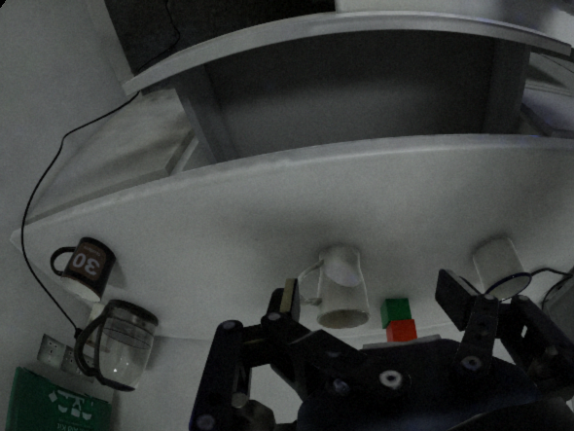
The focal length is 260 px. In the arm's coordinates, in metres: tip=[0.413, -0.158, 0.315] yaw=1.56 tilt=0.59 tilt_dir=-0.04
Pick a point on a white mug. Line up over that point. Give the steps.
White mug: at (347, 299)
Going straight down, the gripper lands at: (333, 89)
Gap right in the picture ≈ 0.002 m
Gap up in the picture ≈ -0.149 m
Picture right, in the arm's axes = (cos(yaw), sin(yaw)) = (cos(1.56), sin(1.56)) = (0.011, 1.000)
Picture up, in the arm's axes = (-sin(yaw), cos(yaw)) = (-1.000, 0.011)
Move = gap right × picture right + gap up × picture up = 0.002 × (0.011, 1.000) + (-0.149) × (-1.000, 0.011) = (0.149, 0.000) m
Goal = tip + move = (0.413, -0.158) + (0.149, 0.000) = (0.562, -0.158) m
Length of the move = √(0.149² + 0.000²) = 0.149 m
Lined up to begin with (within 0.02 m)? 0.149 ≥ 0.02, so no
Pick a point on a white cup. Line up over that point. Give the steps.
White cup: at (505, 261)
Going straight down, the gripper lands at: (333, 89)
Gap right in the picture ≈ 0.257 m
Gap up in the picture ≈ -0.150 m
Picture right, in the arm's axes = (cos(yaw), sin(yaw)) = (cos(1.56), sin(1.56)) = (0.011, 1.000)
Picture up, in the arm's axes = (-sin(yaw), cos(yaw)) = (-1.000, 0.011)
Move = gap right × picture right + gap up × picture up = 0.257 × (0.011, 1.000) + (-0.150) × (-1.000, 0.011) = (0.153, 0.255) m
Goal = tip + move = (0.413, -0.158) + (0.153, 0.255) = (0.566, 0.097) m
Length of the move = √(0.153² + 0.255²) = 0.297 m
Lined up to begin with (within 0.02 m)? 0.297 ≥ 0.02, so no
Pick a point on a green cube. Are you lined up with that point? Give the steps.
Green cube: at (395, 307)
Going straight down, the gripper lands at: (333, 89)
Gap right in the picture ≈ 0.117 m
Gap up in the picture ≈ -0.343 m
Picture right, in the arm's axes = (cos(yaw), sin(yaw)) = (cos(1.56), sin(1.56)) = (0.011, 1.000)
Picture up, in the arm's axes = (-sin(yaw), cos(yaw)) = (-1.000, 0.011)
Move = gap right × picture right + gap up × picture up = 0.117 × (0.011, 1.000) + (-0.343) × (-1.000, 0.011) = (0.344, 0.113) m
Goal = tip + move = (0.413, -0.158) + (0.344, 0.113) = (0.757, -0.045) m
Length of the move = √(0.344² + 0.113²) = 0.362 m
Lined up (within 0.02 m)? 0.362 ≥ 0.02, so no
